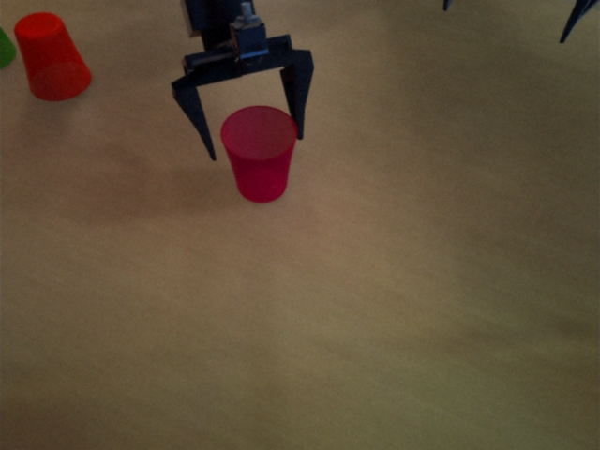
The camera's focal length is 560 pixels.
- 0.03 m of clearance, enough for the red plastic cup at pixel (x=52, y=62)? Answer in JSON.
- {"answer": false}
- Can I get the width of the pink plastic cup at pixel (x=260, y=141)? [metres] Answer in JSON.
- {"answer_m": 0.072}
- Please tell me the depth of the red plastic cup at pixel (x=52, y=62) as seen from the camera. [metres] Answer in JSON.
- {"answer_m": 0.669}
